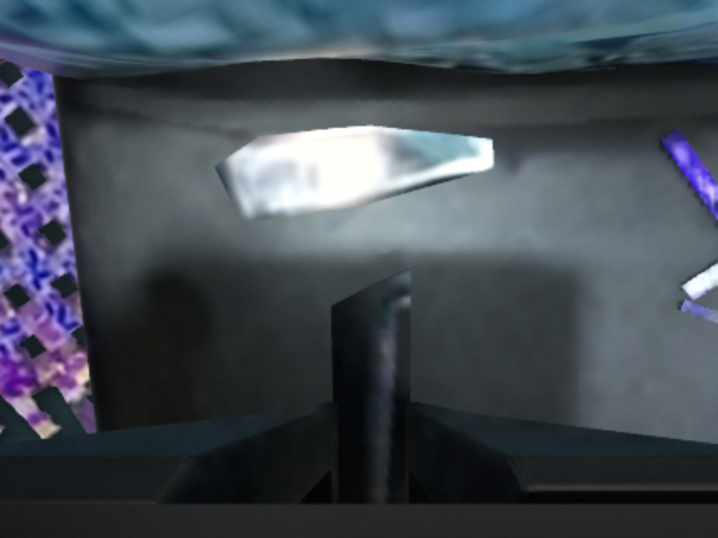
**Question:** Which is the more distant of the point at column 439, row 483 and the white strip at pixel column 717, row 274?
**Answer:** the white strip at pixel column 717, row 274

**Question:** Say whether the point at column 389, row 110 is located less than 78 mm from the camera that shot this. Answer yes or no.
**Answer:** no

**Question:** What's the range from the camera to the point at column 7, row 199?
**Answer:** approximately 345 mm

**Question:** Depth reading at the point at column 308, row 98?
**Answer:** approximately 133 mm

